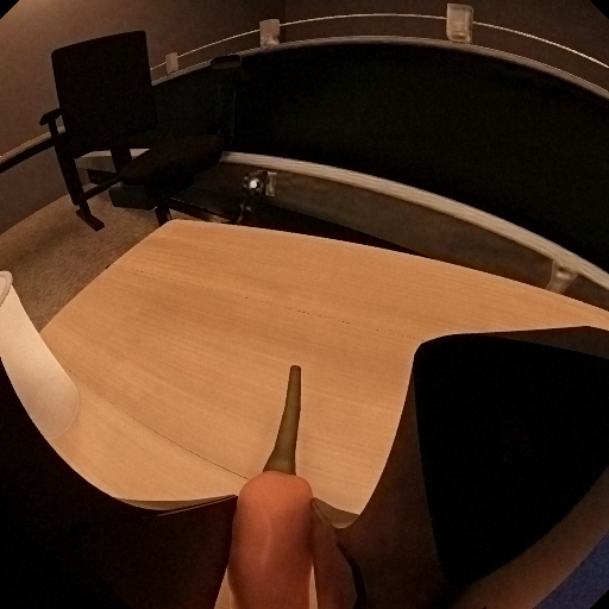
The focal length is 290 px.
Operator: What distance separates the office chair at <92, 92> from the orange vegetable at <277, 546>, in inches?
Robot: 51.2
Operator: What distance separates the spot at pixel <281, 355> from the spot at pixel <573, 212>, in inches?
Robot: 29.5
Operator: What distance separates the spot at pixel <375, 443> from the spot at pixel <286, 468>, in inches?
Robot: 3.6
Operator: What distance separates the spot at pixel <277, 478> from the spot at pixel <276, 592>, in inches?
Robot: 1.8
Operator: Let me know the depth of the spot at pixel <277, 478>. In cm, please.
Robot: 9.7
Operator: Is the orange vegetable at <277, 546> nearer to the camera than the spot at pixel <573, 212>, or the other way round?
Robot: orange vegetable at <277, 546>
